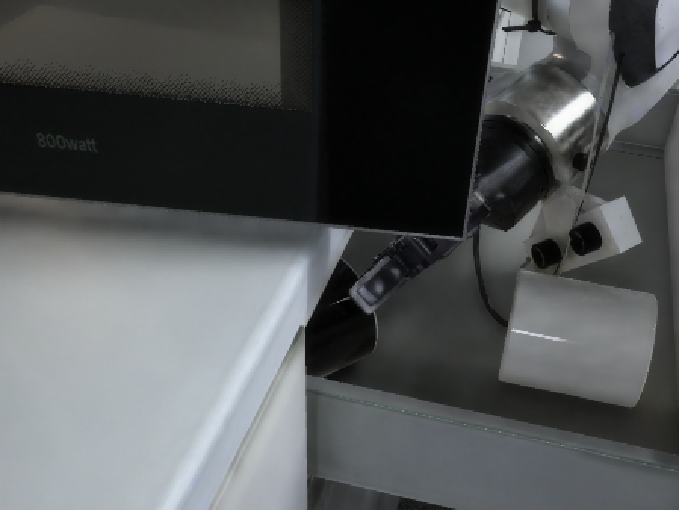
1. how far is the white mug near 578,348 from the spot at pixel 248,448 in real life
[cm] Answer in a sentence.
The actual distance between the spot at pixel 248,448 and the white mug near 578,348 is close to 26.4 cm.
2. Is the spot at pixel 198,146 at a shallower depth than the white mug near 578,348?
Yes
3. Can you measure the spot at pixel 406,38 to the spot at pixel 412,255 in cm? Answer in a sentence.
distance from the spot at pixel 406,38 to the spot at pixel 412,255 is roughly 22.9 cm
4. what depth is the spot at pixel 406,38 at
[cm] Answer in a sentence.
The depth at the spot at pixel 406,38 is 32.0 cm.
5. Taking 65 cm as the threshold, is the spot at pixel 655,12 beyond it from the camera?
No
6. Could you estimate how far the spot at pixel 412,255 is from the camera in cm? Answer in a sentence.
The camera is separated from the spot at pixel 412,255 by 53.2 cm.
